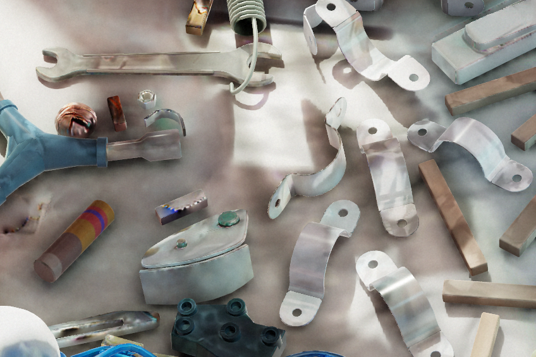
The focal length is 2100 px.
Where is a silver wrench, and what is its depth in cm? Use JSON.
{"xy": [183, 60], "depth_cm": 111.2}
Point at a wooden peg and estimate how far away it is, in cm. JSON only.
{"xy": [516, 242], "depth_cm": 100.6}
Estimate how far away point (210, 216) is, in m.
1.054
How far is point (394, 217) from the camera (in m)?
1.035
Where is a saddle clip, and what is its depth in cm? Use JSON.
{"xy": [351, 30], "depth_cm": 110.5}
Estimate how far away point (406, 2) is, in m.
1.136
